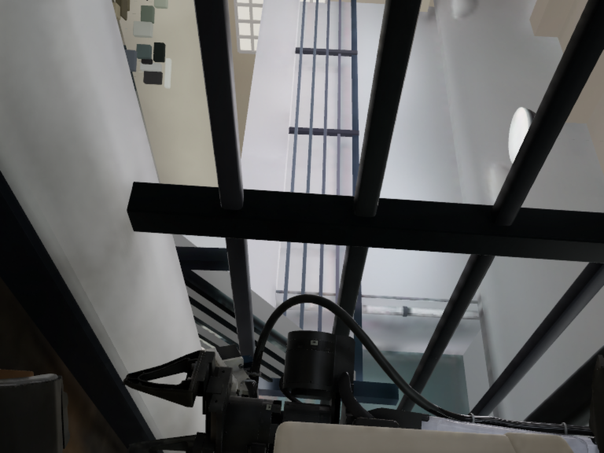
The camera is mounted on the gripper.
Query: Is it the case that the spot at pixel 31,433 lies farther from the camera than the spot at pixel 320,406? Return JSON.
Result: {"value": false}
Query: what is distance of the spot at pixel 574,437 to the camera
Measure in centimetres. Return JSON.
Result: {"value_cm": 58.8}
Query: Work out how far the spot at pixel 568,448 is from the camera's viewpoint. Measure in centimetres. Return JSON.
Result: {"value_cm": 13.4}
